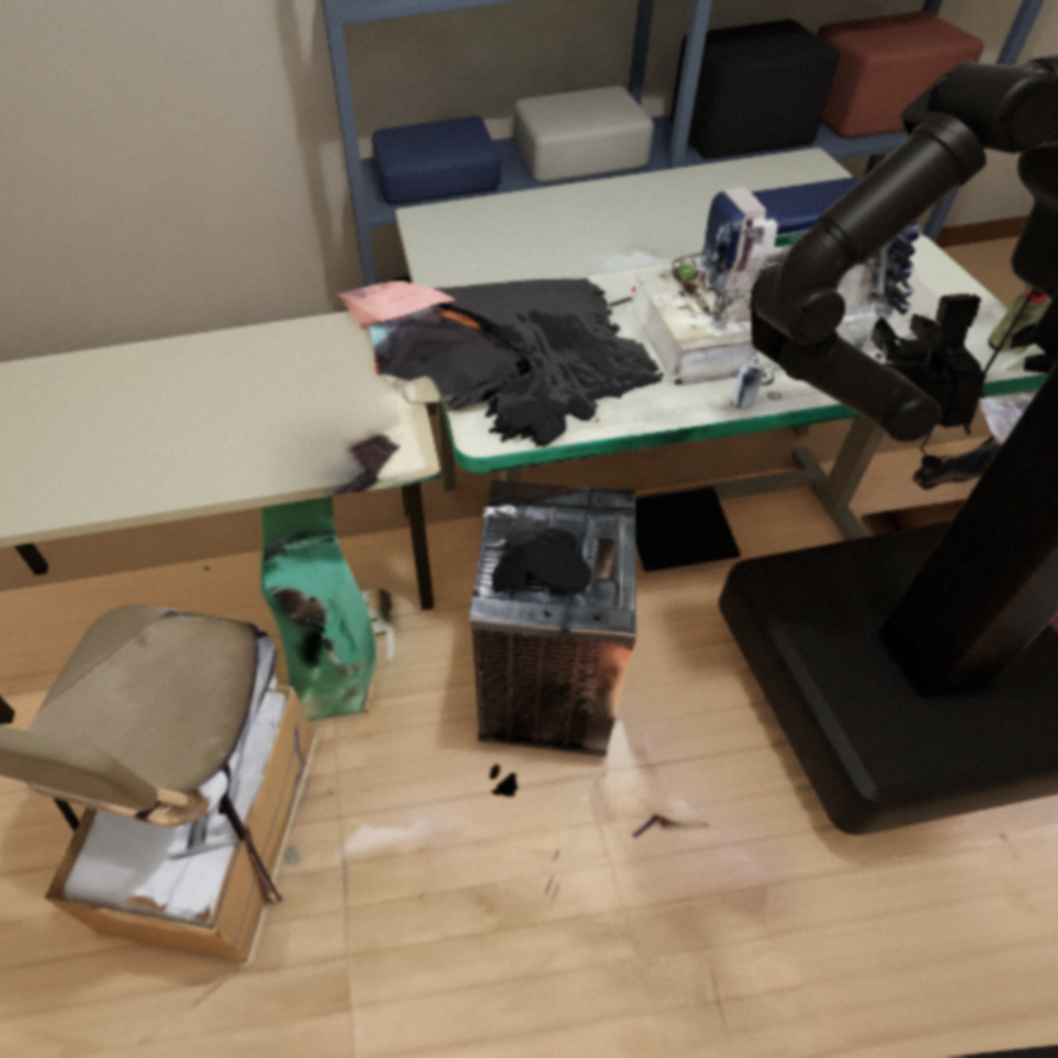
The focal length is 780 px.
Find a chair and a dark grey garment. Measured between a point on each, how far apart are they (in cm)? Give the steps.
Chair: at (123, 744), depth ≈ 141.0 cm
Dark grey garment: at (436, 364), depth ≈ 157.2 cm
Difference across the image ≈ 92.0 cm
Depth difference = 157.2 - 141.0 = 16.2 cm
Total distance = √(difference across the image² + depth difference²) = √(92.0² + 16.2²) = 93.4 cm
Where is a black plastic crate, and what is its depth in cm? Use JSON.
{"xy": [561, 700], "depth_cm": 161.0}
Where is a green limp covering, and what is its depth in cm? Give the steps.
Pixel: (322, 616)
Edge pixels: (275, 620), (361, 595)
Size in pixels = √((361 - 275)² + (620 - 595)²) = 90 px
Real size ≈ 18.5 cm
Depth = focal length × real size / size in pixels = 780 × 18.5 / 90 = 160.3 cm
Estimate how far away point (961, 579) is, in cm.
135.8
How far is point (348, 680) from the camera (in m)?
1.752
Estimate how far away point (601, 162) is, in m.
2.185
